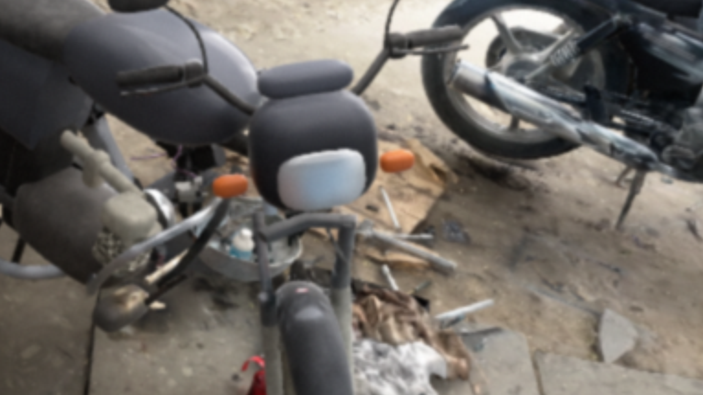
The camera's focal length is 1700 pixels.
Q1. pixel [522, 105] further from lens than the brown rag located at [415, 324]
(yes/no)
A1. Yes.

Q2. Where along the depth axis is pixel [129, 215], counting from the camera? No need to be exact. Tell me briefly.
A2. It's roughly 3.5 m from the lens.

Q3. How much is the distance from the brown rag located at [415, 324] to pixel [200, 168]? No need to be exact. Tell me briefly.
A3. My estimate is 0.7 m.

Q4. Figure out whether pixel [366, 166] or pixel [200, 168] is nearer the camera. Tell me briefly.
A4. Pixel [366, 166], by the look of it.

